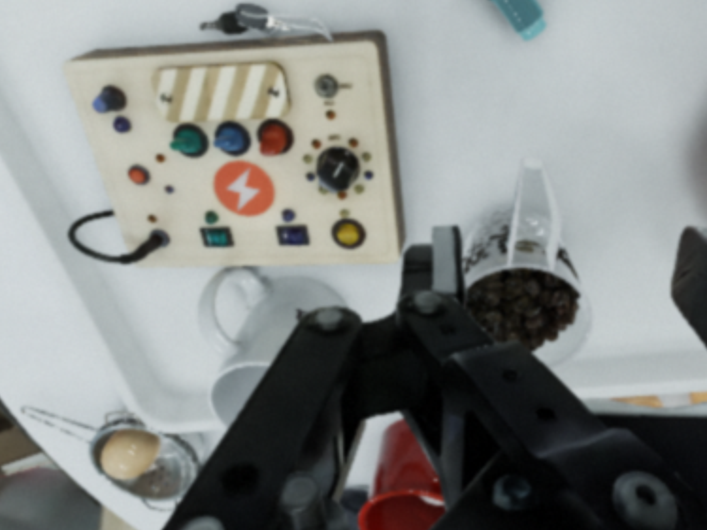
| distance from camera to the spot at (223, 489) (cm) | 8.5 |
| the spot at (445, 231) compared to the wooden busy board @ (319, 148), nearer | spot at (445, 231) |
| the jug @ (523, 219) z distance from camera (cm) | 35.0 |
